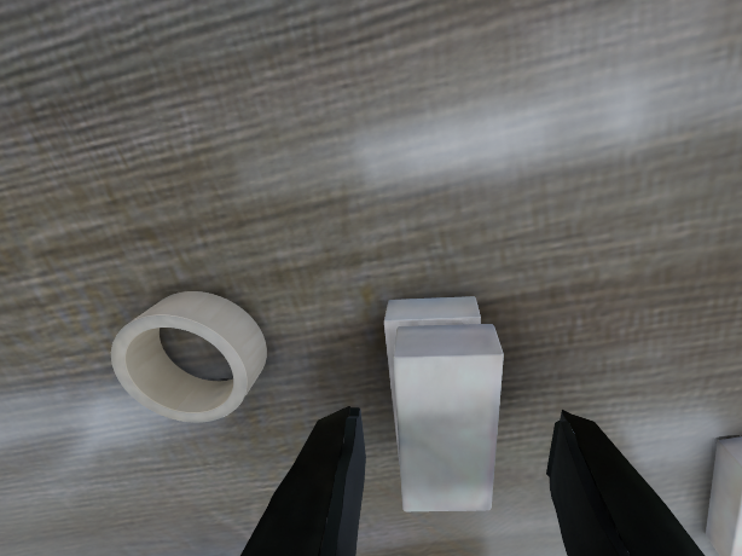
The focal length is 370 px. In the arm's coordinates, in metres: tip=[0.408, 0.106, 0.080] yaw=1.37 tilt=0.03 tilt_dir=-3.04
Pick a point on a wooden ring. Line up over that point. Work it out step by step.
Wooden ring: pixel (230, 330)
Spot straight below the gripper: (452, 401)
Offset right in the image ≈ -0.069 m
Offset up in the image ≈ 0.025 m
Image right, in the arm's axes = (cos(yaw), sin(yaw)) = (cos(1.37), sin(1.37)) = (0.199, 0.980)
Image up, in the arm's axes = (-sin(yaw), cos(yaw)) = (-0.980, 0.199)
Move = offset right × image right + offset up × image up = -0.069 × (0.199, 0.980) + 0.025 × (-0.980, 0.199) = (-0.038, -0.063) m
New position = tip + move = (0.408, 0.106) + (-0.038, -0.063) = (0.370, 0.043) m
Length of the move = √((-0.038)² + (-0.063)²) = 0.074 m
Lined up before the move (within 0.02 m)? 0.074 ≥ 0.02, so no
